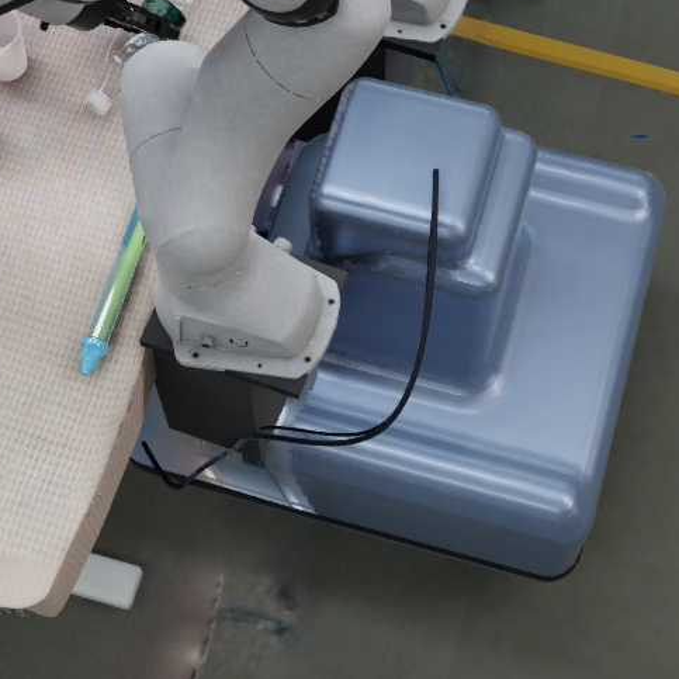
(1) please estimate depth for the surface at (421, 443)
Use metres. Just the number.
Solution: 2.15
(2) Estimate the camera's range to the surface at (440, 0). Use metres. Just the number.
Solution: 1.98
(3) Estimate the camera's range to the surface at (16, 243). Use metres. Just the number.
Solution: 1.90
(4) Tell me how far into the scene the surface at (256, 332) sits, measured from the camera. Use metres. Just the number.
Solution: 1.76
